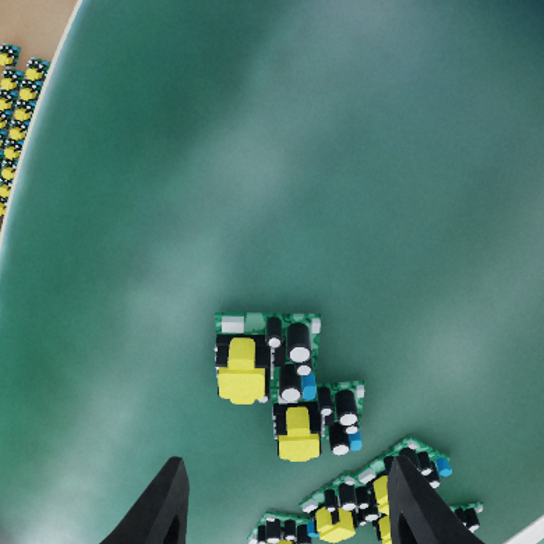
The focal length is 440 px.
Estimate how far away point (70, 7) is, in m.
0.46
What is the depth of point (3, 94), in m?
0.51
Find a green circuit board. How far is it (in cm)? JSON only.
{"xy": [290, 352], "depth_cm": 13.6}
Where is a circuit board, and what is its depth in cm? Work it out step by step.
Position in the image: (345, 410)
Opposite edges: (273, 425), (361, 418)
Size in the image = sqrt((361 - 273)^2 + (425 - 418)^2) = 88 px
Real size ≈ 3.2 cm
Depth = focal length * real size / size in the image = 440 * 3.2 / 88 = 16.0 cm
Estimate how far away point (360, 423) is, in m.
0.17
